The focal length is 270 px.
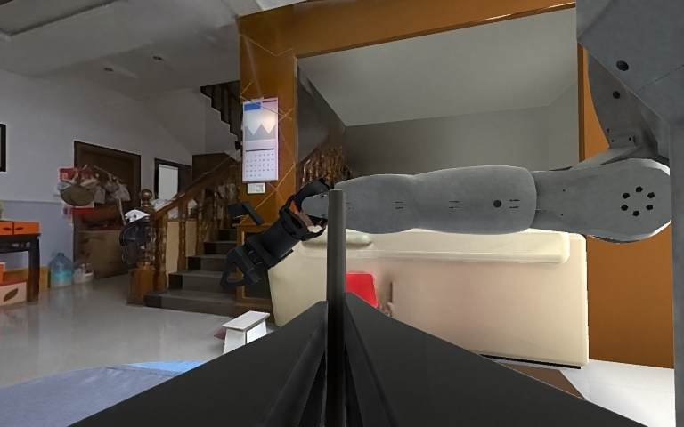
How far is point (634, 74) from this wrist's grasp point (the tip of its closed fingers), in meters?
0.288

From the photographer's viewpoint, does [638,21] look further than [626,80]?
No

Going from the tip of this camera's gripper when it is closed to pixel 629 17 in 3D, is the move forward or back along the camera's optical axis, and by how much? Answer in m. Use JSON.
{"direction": "forward", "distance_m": 0.098}

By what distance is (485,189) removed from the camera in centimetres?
36.7

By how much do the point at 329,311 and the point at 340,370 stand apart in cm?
1.6

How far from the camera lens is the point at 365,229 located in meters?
0.411

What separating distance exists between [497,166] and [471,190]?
0.062 m

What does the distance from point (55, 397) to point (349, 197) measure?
63.9cm

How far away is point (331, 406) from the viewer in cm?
7.2

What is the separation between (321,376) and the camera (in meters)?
0.067

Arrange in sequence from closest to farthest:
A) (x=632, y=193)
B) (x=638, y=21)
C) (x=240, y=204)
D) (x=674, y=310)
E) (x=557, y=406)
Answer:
(x=557, y=406) → (x=638, y=21) → (x=674, y=310) → (x=632, y=193) → (x=240, y=204)

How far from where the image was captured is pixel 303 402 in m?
0.040

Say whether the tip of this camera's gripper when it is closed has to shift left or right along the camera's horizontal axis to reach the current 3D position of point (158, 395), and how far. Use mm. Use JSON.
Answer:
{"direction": "left", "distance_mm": 16}

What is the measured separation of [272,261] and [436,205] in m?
0.283

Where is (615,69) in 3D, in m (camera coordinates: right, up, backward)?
(0.217, 0.114, -0.213)

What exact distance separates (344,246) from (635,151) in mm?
468

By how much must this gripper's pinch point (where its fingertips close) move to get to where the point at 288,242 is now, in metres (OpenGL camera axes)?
(-0.091, -0.018, -0.382)

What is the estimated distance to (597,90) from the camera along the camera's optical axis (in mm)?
383

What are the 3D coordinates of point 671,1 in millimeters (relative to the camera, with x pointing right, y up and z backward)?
(195, 125, -159)

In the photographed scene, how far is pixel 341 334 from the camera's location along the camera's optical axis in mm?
78

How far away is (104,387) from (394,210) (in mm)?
635

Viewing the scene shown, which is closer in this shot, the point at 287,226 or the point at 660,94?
the point at 660,94

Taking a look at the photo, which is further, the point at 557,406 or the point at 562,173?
the point at 562,173

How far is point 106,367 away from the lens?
1.885 feet

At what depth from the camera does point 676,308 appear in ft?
0.668

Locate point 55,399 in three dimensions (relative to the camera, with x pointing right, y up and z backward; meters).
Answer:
(-0.506, -0.330, -0.476)

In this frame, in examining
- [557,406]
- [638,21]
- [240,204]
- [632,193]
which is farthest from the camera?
[240,204]
